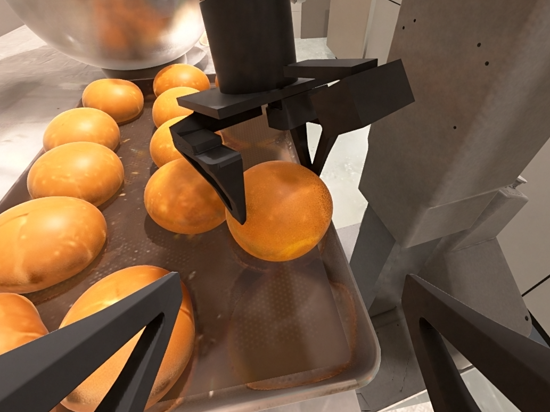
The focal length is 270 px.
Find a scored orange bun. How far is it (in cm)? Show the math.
Pixel: (32, 235)
Opposite edges: (19, 204), (52, 285)
Size in pixels = sqrt((52 - 19)^2 + (285 - 204)^2) = 87 px
True size: about 8.3 cm
Depth = focal length * true size / size in pixels = 270 * 8.3 / 87 = 25.8 cm
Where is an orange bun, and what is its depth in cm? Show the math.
Pixel: (280, 187)
Opposite edges: (255, 257), (303, 166)
Size in pixels = sqrt((303 - 255)^2 + (257 - 166)^2) = 103 px
True size: about 8.7 cm
Depth = focal length * true size / size in pixels = 270 * 8.7 / 103 = 22.8 cm
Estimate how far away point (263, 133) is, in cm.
45.8
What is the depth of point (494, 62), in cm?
26.6
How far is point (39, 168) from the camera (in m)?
0.304
